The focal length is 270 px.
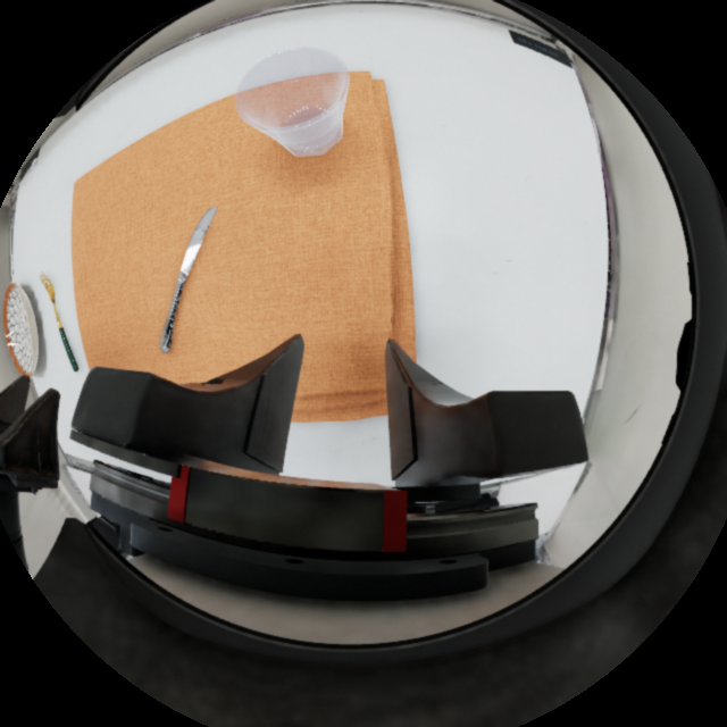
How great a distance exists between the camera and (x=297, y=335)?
0.141 m

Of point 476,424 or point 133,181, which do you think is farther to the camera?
point 133,181

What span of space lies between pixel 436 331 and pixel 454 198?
5.60 inches

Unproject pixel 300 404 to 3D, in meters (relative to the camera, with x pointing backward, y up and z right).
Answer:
(-0.290, -0.045, -0.069)

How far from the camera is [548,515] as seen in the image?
1.350 feet

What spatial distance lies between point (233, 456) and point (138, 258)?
323mm

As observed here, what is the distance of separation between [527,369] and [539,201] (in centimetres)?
20.4

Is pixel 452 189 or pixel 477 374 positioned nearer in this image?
pixel 452 189

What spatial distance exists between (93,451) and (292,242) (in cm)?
58.1

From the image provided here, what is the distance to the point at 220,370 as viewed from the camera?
27.5 cm

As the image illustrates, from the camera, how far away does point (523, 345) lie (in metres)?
0.285

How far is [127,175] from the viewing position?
19.1 centimetres

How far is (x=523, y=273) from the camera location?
25.6cm

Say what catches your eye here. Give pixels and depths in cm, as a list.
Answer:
- translucent drinking cup (293, 115): 18.1 cm
- silver table knife (169, 328): 25.8 cm

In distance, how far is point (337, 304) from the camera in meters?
0.246

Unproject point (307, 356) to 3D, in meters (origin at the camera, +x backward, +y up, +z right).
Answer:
(-0.266, 0.007, -0.056)

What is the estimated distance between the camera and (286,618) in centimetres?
1.7

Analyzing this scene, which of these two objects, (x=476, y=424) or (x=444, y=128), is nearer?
(x=476, y=424)
